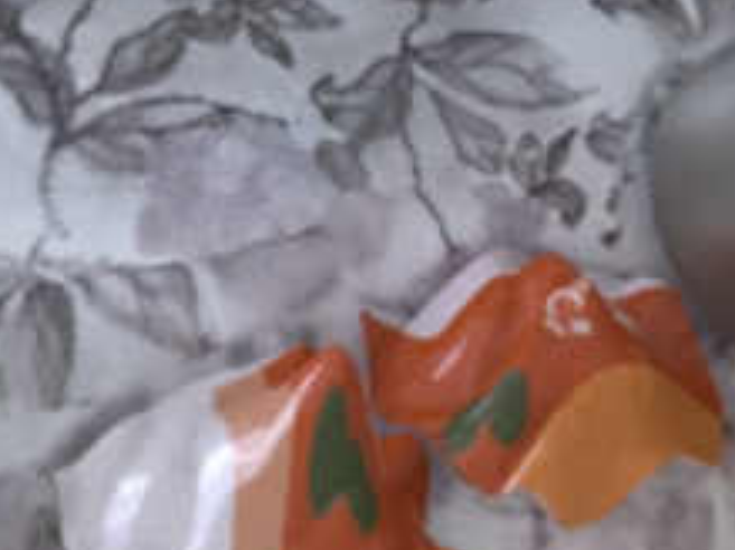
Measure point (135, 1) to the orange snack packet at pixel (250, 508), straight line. 156 millimetres
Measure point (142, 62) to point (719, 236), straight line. 180 millimetres
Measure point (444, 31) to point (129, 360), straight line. 151 millimetres
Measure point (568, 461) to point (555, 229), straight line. 85 millimetres
